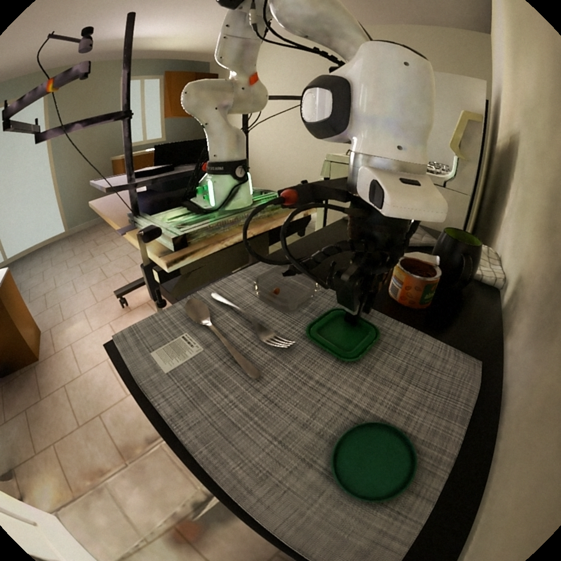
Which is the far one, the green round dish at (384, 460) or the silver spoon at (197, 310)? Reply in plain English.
Seen from the camera, of the green round dish at (384, 460) and the silver spoon at (197, 310) the further one is the silver spoon.
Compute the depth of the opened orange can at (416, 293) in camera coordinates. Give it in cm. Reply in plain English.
The image puts the opened orange can at (416, 293) at a depth of 38.0 cm.
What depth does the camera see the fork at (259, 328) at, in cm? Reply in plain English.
The depth of the fork at (259, 328) is 34.8 cm.
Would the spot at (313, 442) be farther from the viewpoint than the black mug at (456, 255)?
No
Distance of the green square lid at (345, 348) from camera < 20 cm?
No
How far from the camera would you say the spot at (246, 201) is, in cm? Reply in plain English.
In camera coordinates, the spot at (246, 201) has a depth of 73.0 cm.
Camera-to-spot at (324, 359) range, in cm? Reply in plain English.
In camera coordinates, the spot at (324, 359) has a depth of 31.1 cm.
